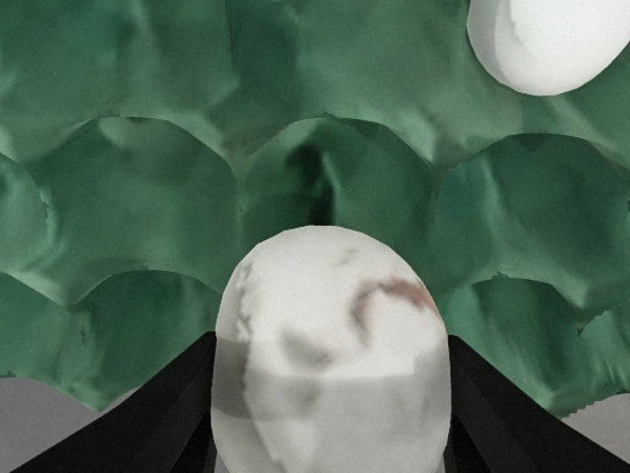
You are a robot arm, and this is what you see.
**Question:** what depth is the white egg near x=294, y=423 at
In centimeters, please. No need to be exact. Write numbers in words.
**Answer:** Nine centimetres.

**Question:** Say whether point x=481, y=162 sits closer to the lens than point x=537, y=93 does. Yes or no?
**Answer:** No.

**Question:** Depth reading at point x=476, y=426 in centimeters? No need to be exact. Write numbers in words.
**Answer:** Nine centimetres.

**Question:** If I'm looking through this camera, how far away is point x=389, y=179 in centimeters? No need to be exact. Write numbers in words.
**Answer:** Eighteen centimetres.

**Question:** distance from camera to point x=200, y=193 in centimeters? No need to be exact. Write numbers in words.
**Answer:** Eighteen centimetres.

